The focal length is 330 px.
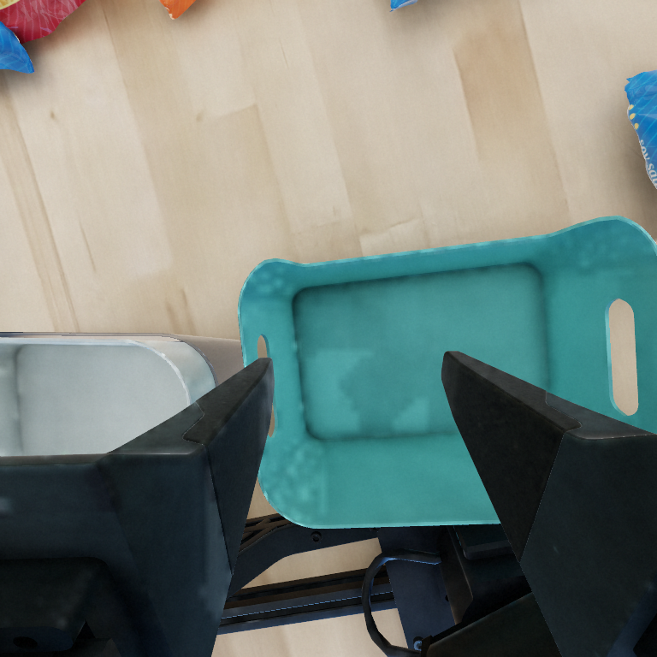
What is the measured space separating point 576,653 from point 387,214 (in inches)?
8.91

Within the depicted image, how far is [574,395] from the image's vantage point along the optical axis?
8.15 inches

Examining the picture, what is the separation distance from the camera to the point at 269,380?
10.0 centimetres

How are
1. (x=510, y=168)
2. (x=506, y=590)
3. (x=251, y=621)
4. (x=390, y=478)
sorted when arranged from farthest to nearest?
(x=251, y=621), (x=510, y=168), (x=390, y=478), (x=506, y=590)

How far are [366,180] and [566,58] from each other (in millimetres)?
150

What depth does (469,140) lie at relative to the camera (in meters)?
0.228

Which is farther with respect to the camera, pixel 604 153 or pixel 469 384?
pixel 604 153

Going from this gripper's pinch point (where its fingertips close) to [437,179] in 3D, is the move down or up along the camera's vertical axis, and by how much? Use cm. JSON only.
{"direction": "up", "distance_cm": 12.0}

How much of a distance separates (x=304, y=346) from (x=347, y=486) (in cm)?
10.0

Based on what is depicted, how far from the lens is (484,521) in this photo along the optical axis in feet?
0.531

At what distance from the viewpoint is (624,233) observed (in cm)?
15.2

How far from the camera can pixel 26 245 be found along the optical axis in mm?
270

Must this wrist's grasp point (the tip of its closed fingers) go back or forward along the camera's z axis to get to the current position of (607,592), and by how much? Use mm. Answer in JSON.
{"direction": "back", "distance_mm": 59}

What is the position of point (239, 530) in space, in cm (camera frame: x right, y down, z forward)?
(-2.1, 4.7, 7.7)

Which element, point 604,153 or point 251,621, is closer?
point 604,153

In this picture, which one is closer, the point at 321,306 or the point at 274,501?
the point at 274,501

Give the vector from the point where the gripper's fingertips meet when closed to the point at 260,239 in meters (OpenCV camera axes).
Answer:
(-0.060, -0.082, 0.137)

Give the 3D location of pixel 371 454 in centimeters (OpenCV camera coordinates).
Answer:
(3.0, 8.6, 22.6)

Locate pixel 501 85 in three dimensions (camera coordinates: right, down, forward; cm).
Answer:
(11.7, -16.4, 22.3)

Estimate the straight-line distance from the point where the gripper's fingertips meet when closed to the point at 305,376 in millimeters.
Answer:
142

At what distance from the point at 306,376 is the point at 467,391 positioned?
16.8 centimetres

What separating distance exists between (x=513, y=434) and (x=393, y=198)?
0.656 ft

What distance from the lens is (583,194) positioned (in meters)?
0.223

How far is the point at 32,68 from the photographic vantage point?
0.246 m

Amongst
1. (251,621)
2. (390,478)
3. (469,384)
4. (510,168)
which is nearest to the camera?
(469,384)

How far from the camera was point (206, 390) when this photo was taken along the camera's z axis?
0.163 m

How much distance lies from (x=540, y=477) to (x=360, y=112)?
0.818ft
